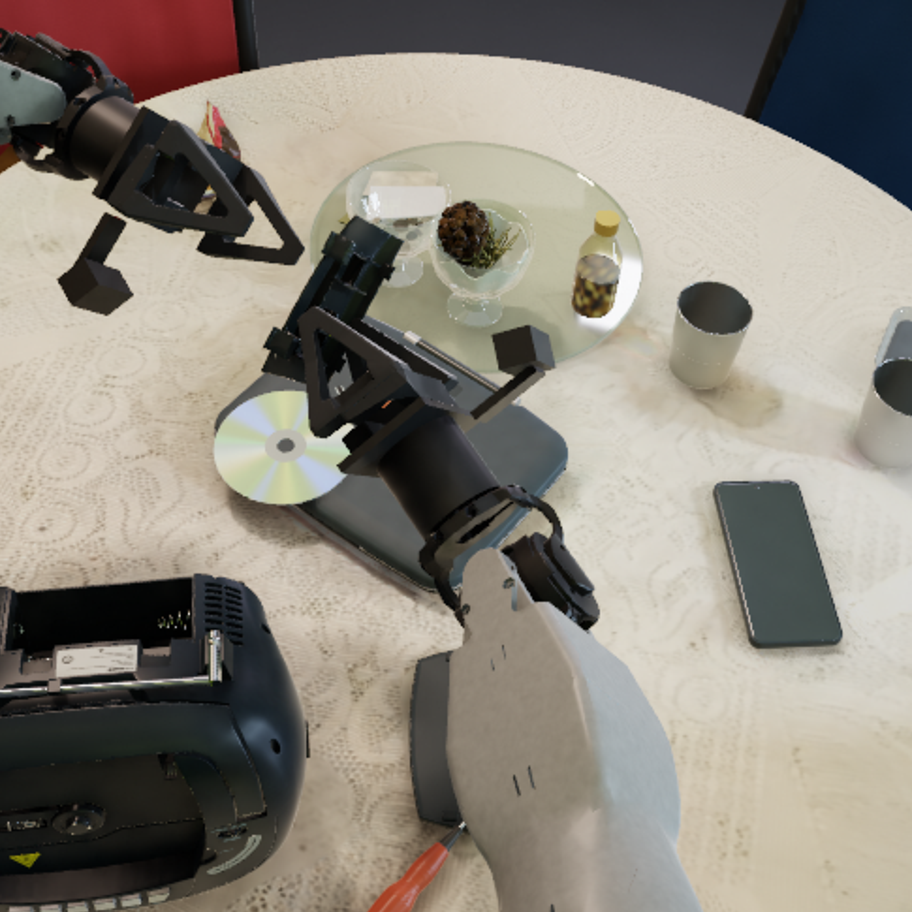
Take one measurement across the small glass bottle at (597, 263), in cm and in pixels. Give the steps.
Real span ≈ 4.2 cm
Endpoints: (577, 260), (622, 268)
Span in pixels = √((622 - 577)² + (268 - 260)²) = 46 px
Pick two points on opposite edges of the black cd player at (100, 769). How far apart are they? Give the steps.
Real span ≈ 21.0 cm
Endpoints: (89, 584), (110, 911)
Span in pixels = √((110 - 89)² + (911 - 584)²) = 328 px
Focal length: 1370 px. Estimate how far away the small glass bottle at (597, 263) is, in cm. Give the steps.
Distance from the camera = focal length × real span / span in pixels = 1370 × 4.2 / 46 = 125.1 cm
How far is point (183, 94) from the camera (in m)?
1.521
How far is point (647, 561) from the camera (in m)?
1.150
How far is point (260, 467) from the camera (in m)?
1.140
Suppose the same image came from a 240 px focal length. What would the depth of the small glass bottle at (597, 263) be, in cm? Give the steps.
Distance from the camera = focal length × real span / span in pixels = 240 × 4.2 / 46 = 21.9 cm
